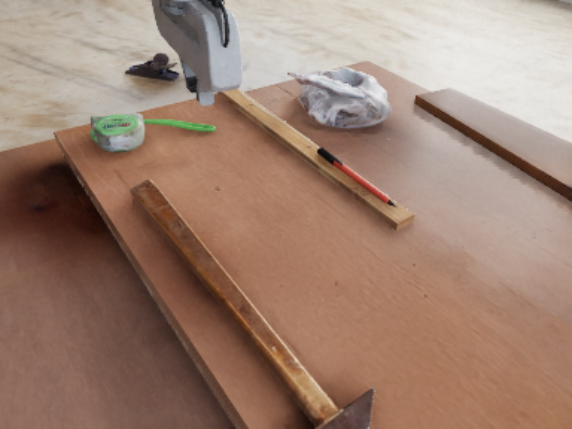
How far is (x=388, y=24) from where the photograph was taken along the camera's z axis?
158.6 cm

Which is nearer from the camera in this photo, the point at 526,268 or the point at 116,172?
the point at 526,268

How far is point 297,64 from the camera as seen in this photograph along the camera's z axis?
4.167 feet

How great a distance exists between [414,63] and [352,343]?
3.625ft

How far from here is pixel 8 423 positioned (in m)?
0.390

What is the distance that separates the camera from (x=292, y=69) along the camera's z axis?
4.083 feet

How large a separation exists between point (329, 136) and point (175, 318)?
0.452 meters

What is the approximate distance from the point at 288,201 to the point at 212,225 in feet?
0.325

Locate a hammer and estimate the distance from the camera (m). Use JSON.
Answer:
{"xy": [319, 410], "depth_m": 0.338}

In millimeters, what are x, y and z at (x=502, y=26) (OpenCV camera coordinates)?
(785, -682, 1629)

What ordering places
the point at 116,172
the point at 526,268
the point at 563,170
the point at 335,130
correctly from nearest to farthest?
1. the point at 526,268
2. the point at 116,172
3. the point at 563,170
4. the point at 335,130

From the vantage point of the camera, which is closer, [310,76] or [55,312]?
[55,312]

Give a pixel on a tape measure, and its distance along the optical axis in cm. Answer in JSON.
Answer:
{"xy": [107, 130], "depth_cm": 62.4}

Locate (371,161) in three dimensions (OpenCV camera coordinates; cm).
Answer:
(13.5, -8.3, 71.5)

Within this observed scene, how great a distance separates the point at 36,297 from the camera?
49.5cm

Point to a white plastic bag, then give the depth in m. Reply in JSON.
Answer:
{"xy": [355, 90], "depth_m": 0.782}

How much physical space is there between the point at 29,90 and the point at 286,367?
39.75 inches

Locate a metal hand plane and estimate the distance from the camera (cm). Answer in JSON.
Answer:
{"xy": [164, 73], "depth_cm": 115.1}

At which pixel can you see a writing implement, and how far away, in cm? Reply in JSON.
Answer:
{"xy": [346, 170], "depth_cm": 58.7}

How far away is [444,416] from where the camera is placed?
14.00 inches

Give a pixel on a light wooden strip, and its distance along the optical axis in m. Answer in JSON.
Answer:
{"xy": [377, 206], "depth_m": 0.543}

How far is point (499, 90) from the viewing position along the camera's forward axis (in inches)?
46.56

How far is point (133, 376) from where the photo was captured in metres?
0.424
